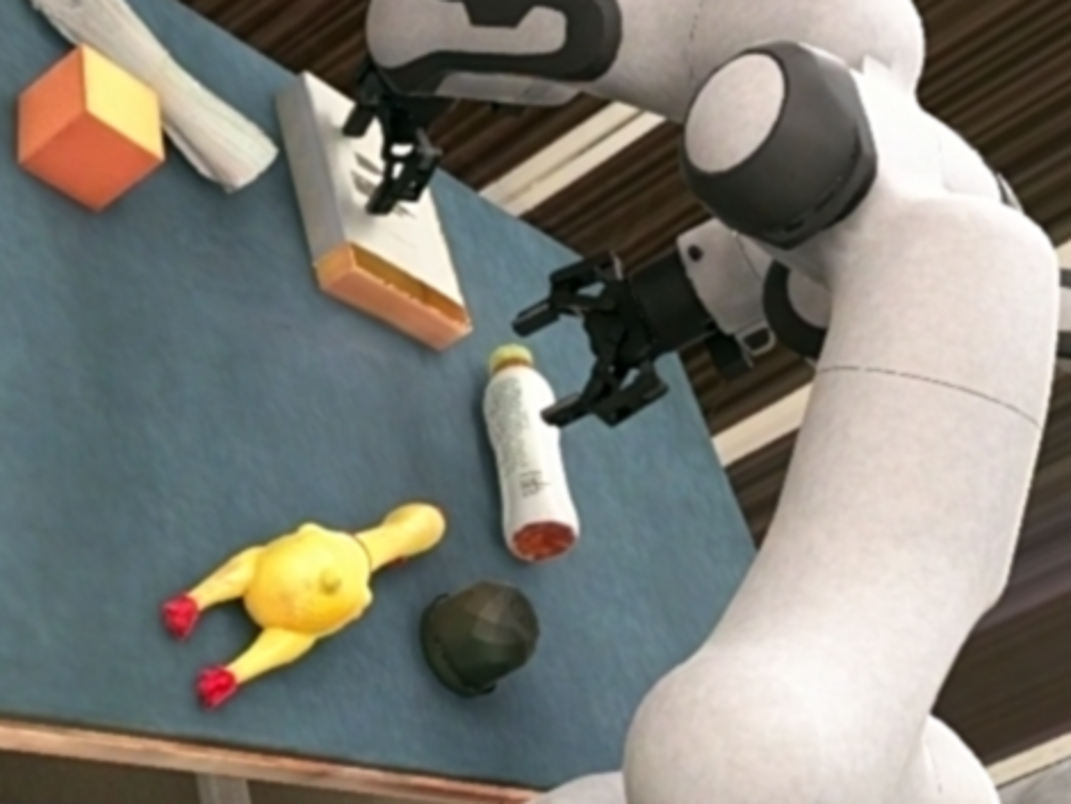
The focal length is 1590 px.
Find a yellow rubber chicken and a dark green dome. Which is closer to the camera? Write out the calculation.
Yellow rubber chicken: at (333, 572), depth ~ 101.4 cm
Dark green dome: at (470, 632), depth ~ 117.1 cm
Compare the depths: 101.4 < 117.1
Closer to the camera: yellow rubber chicken
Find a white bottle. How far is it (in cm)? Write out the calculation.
Pixel: (541, 536)
Edge pixels: (496, 465), (557, 453)
Size in the image = sqrt((557 - 496)**2 + (465 - 453)**2) = 62 px
Physical size ~ 5.6 cm
Distance = focal length * physical size / size in the image = 1590 * 5.6 / 62 = 143.6 cm
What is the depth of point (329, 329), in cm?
133.7
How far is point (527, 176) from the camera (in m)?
2.068
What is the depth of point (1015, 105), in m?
1.968
